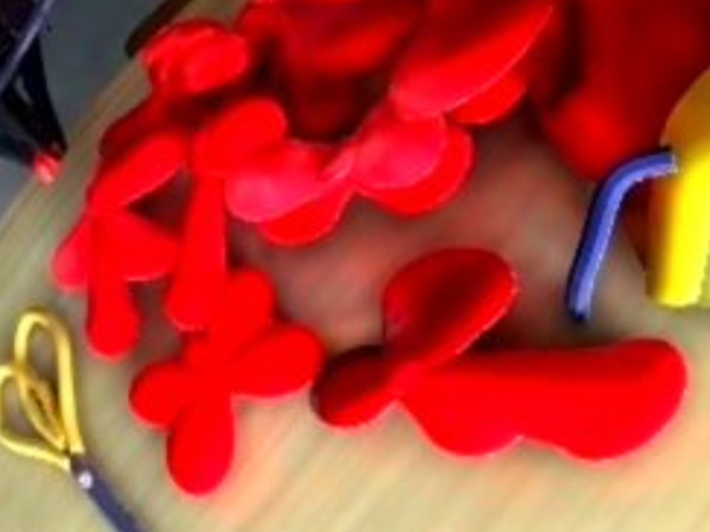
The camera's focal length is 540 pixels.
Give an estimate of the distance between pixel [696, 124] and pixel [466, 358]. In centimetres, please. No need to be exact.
~12 cm

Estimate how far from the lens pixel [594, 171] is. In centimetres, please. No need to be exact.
~22 cm

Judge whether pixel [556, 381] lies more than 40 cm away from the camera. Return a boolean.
False

